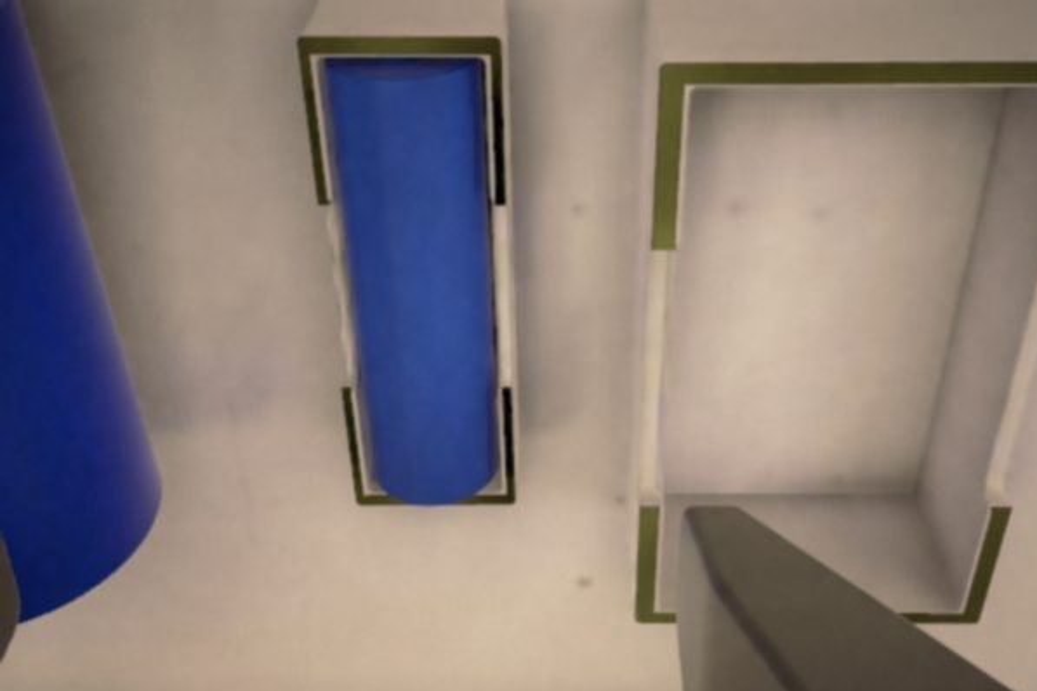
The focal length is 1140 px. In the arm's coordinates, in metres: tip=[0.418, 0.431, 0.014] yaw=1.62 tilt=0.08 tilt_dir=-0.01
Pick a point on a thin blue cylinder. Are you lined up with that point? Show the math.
Thin blue cylinder: pixel (414, 422)
Going straight down, the gripper lands at: (399, 302)
Offset right in the image ≈ 0.001 m
Offset up in the image ≈ -0.014 m
Image right, in the arm's axes = (cos(yaw), sin(yaw)) = (cos(1.62), sin(1.62)) = (-0.049, 0.999)
Image up, in the arm's axes = (-sin(yaw), cos(yaw)) = (-0.999, -0.049)
Move = offset right × image right + offset up × image up = 0.001 × (-0.049, 0.999) + (-0.014) × (-0.999, -0.049) = (0.014, 0.002) m
Target = tip + move = (0.418, 0.431) + (0.014, 0.002) = (0.432, 0.433) m
Length of the move = √(0.014² + 0.002²) = 0.014 m
Lined up (within 0.02 m)? 0.014 < 0.02, so yes
